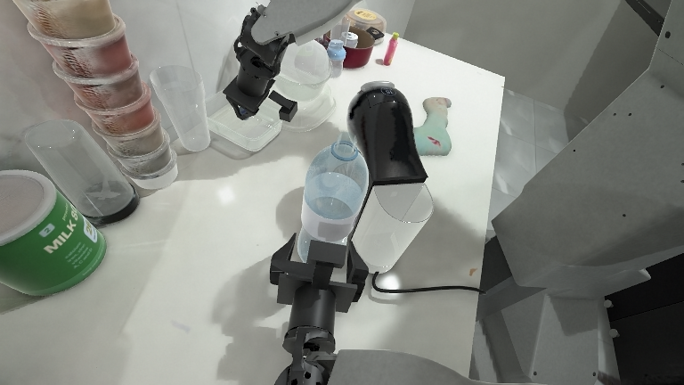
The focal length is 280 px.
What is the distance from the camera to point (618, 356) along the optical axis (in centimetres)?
116.1

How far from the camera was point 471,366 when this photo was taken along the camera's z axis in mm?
825

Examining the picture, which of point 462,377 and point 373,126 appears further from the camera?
point 373,126

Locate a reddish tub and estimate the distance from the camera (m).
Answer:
(85, 57), 0.338 m

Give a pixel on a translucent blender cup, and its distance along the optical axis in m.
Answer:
(94, 179), 0.425 m

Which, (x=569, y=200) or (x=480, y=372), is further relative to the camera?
(x=480, y=372)

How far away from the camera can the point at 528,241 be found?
564 mm

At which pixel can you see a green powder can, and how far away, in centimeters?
[65,229], 37.7 centimeters

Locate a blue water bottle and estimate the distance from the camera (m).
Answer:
[330,211], 0.352 m

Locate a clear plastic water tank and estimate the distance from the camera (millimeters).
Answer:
(400, 215), 498 millimeters

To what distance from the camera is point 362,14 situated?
111.8 centimetres

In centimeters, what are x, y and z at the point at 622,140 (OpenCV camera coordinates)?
(41.8, -7.8, 41.4)

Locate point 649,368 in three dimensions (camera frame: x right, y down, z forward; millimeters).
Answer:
(1149, 657, 1037)

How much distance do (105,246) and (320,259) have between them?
404mm

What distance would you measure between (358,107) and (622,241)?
0.442 metres

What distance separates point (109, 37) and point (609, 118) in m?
0.714

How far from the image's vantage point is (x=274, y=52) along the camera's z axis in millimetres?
456

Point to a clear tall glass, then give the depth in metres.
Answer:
(184,82), 0.569 metres

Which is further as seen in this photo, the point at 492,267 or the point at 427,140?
the point at 427,140

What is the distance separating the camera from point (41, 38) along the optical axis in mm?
315

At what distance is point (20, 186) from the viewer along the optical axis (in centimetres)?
35.8

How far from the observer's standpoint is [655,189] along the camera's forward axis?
0.369 metres

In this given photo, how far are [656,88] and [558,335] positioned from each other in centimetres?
66.1
